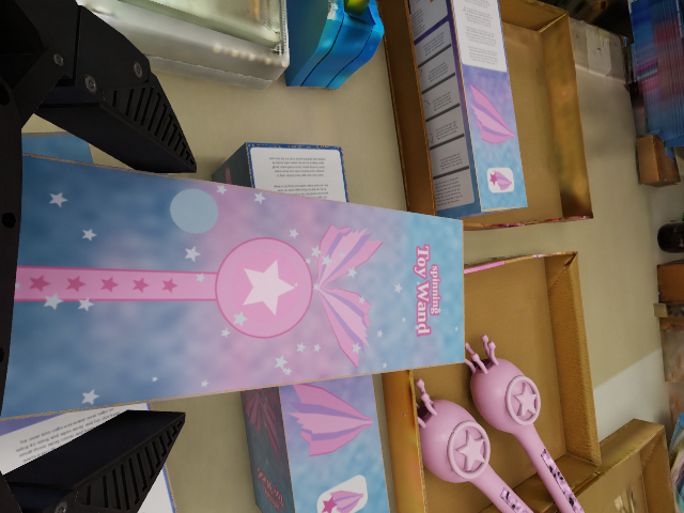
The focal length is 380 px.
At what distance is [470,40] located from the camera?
16.63 inches

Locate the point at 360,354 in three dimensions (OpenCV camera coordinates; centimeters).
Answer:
(1.1, 5.7, 22.3)

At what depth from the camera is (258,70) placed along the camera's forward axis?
0.353 metres

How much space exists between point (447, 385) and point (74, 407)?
451 millimetres

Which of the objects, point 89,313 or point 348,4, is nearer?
point 89,313

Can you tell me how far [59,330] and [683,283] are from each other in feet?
3.665

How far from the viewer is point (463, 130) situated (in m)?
0.419

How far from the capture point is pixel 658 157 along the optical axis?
0.843m

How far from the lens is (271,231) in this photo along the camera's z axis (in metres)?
0.198

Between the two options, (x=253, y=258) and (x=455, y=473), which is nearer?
(x=253, y=258)

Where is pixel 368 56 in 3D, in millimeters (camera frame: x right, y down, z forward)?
(26, -198, 382)

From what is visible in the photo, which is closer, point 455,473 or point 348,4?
point 348,4

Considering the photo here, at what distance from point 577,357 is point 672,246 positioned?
496mm

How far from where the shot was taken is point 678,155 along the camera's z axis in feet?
2.928

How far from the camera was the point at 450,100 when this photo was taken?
0.427 meters

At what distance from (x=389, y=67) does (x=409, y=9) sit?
65 millimetres

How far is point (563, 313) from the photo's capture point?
2.077 feet
